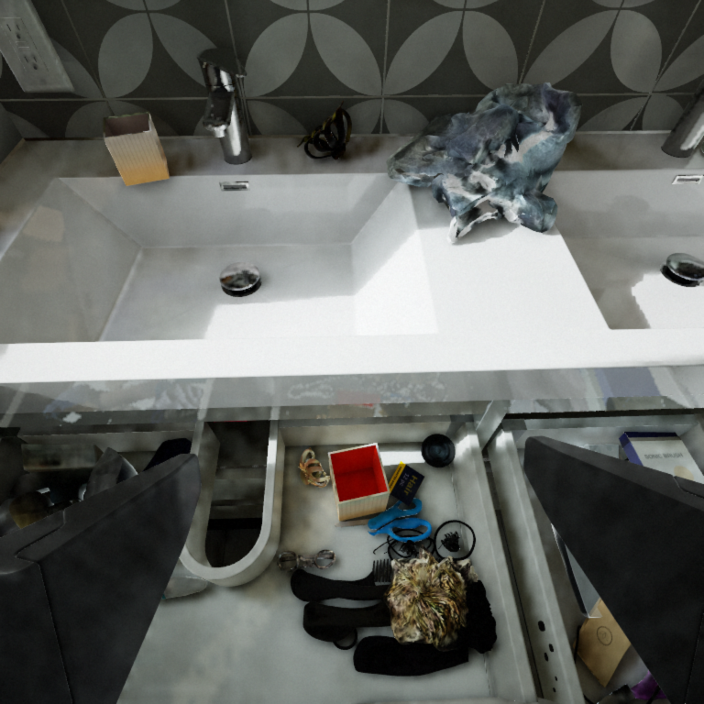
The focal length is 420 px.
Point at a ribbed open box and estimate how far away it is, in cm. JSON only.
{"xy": [130, 140], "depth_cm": 59.2}
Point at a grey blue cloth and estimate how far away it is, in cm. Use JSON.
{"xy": [523, 137], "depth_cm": 55.4}
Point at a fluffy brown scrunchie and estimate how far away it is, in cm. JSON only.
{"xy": [437, 612], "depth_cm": 49.9}
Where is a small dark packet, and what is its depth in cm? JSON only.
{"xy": [406, 483], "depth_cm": 62.7}
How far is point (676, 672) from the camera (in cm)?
6.9
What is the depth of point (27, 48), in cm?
60.7
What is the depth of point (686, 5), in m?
0.598
